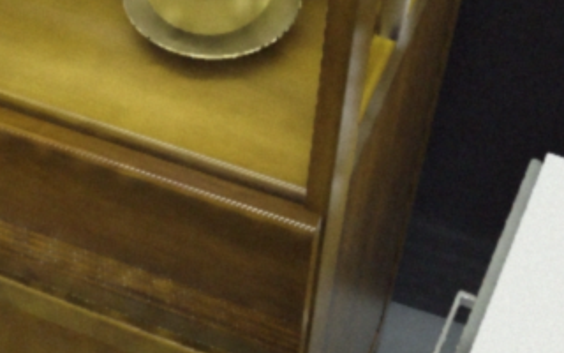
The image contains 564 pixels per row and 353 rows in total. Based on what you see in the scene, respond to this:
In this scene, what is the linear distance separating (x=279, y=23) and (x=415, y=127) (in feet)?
1.105

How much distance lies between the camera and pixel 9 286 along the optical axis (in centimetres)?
78.8

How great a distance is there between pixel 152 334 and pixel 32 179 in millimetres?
148

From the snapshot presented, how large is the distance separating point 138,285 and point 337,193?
163 millimetres

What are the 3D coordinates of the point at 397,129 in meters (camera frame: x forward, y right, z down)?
(0.850, 0.084, -0.034)

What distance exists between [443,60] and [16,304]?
1.440ft

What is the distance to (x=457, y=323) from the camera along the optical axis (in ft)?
4.906

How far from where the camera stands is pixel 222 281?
681 mm

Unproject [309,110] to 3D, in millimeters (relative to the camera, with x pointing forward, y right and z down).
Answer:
(657, 15, -37)

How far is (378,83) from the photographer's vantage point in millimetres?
650

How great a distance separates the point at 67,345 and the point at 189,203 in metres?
0.241

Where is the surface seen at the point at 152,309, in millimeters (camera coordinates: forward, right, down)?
(736, -83, 85)

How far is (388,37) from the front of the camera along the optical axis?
2.198 ft

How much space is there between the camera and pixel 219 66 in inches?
26.57

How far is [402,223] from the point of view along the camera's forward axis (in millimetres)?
1202

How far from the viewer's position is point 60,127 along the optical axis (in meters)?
0.650

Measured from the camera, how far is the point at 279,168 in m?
0.629
